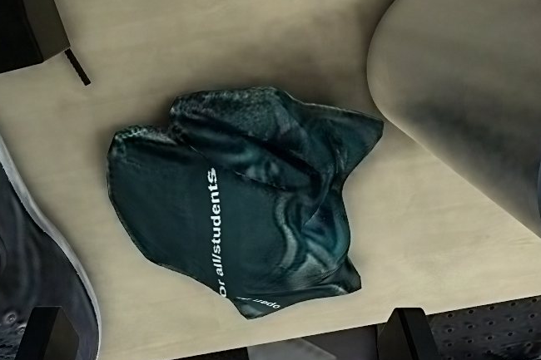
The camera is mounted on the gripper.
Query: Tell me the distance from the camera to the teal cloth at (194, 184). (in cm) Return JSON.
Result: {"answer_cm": 23.2}
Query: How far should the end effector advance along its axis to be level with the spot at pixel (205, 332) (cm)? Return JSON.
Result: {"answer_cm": 8.7}
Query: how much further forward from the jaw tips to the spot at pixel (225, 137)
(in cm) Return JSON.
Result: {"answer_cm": 11.4}
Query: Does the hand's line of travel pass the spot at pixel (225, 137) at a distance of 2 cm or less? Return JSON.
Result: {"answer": false}
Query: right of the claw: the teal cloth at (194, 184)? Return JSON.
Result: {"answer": false}
